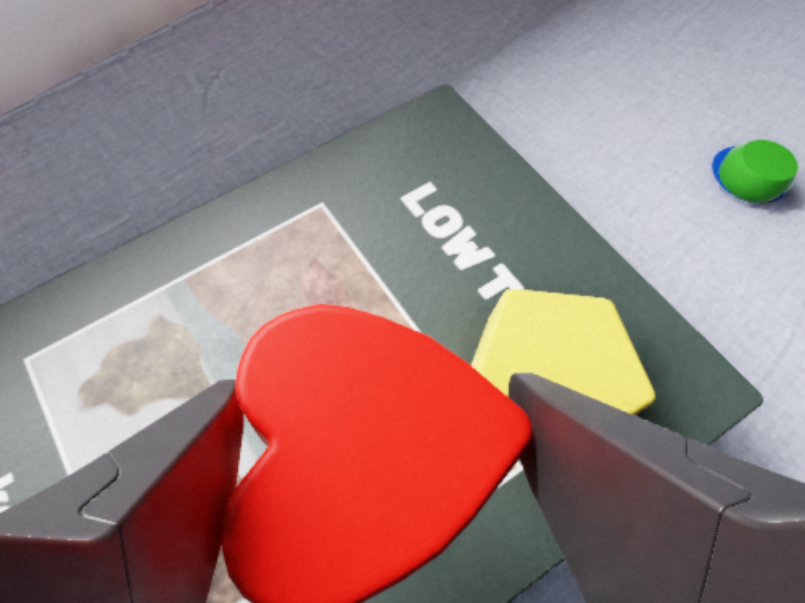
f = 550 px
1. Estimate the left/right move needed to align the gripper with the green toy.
17.6 centimeters right.
